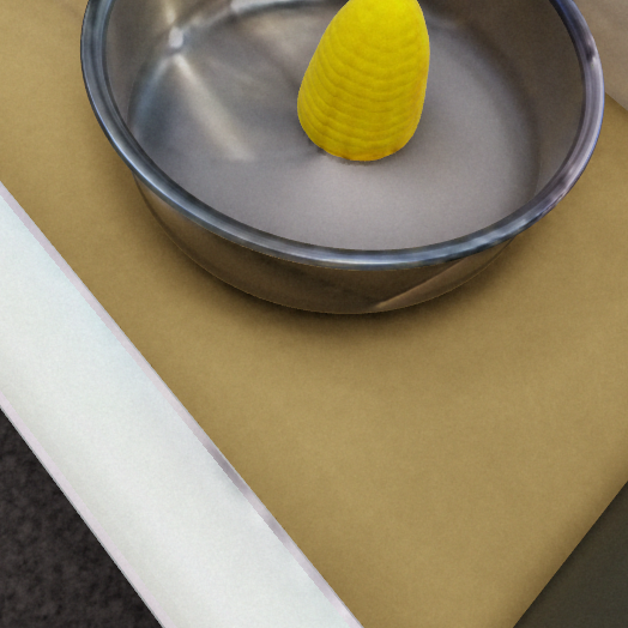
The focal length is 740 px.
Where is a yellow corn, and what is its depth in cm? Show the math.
Location: (380, 59)
Endpoints: (314, 52), (425, 90)
Apparent span = sqrt((425 - 314)^2 + (90 - 52)^2) = 117 px
Physical span: about 2.7 cm
Depth = focal length * physical span / apparent span = 740 * 2.7 / 117 = 17.1 cm
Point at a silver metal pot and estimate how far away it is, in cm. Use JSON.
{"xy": [505, 53], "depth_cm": 19.4}
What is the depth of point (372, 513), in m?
0.14
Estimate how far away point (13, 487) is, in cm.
52.6
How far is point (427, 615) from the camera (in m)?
0.13
